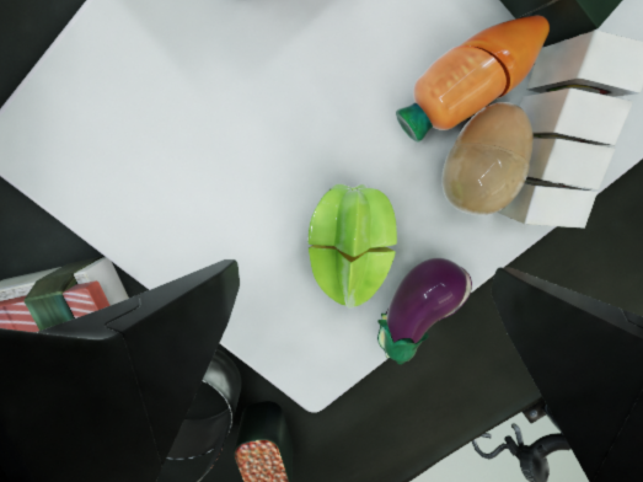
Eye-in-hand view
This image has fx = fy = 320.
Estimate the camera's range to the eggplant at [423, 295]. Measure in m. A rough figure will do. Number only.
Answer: 0.19
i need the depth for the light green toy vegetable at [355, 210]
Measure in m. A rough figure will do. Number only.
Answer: 0.16
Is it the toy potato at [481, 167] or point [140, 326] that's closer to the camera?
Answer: point [140, 326]
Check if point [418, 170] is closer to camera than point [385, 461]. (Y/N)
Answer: Y
